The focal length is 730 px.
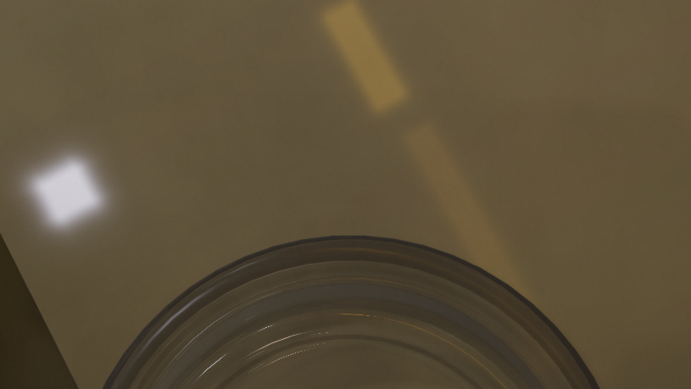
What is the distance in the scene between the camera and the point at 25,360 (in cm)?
24.7

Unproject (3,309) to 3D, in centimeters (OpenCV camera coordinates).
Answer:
(-11.7, 3.9, 25.0)

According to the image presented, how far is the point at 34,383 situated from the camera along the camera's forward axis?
246mm

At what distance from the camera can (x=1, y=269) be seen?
0.826 feet

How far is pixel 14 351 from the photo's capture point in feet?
0.81

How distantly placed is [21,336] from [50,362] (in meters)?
0.01

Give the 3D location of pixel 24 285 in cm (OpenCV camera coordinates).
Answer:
(-11.0, 3.1, 25.1)

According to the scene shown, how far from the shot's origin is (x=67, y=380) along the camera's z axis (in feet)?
0.81

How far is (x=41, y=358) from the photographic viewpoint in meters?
0.25

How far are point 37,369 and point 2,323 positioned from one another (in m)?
0.02

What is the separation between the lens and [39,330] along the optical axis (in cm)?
24.9

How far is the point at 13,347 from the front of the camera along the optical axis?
0.25 m

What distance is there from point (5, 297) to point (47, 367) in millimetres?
28

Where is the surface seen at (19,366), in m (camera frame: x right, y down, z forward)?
(-0.110, 0.058, 0.247)

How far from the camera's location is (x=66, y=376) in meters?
0.25
